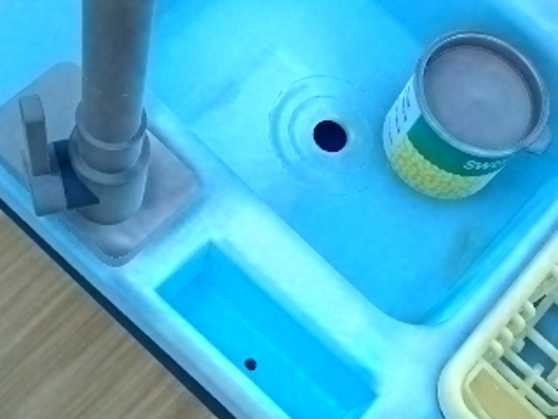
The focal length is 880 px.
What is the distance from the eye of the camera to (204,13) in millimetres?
464

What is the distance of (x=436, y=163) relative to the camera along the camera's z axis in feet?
1.379

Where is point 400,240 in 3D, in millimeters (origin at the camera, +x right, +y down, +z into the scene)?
(60, 16, 436)

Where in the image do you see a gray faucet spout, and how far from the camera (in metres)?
(108, 107), 0.264 metres

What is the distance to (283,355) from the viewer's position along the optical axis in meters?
0.378

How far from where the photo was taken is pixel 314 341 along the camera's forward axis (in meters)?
0.349

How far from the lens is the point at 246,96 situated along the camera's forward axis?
450 millimetres

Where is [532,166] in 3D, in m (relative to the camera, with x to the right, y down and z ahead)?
(0.134, -0.021, 0.469)

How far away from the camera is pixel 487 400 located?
1.220 ft

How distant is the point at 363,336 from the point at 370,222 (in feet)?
0.322

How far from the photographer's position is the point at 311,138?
1.480ft

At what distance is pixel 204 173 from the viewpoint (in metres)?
0.363
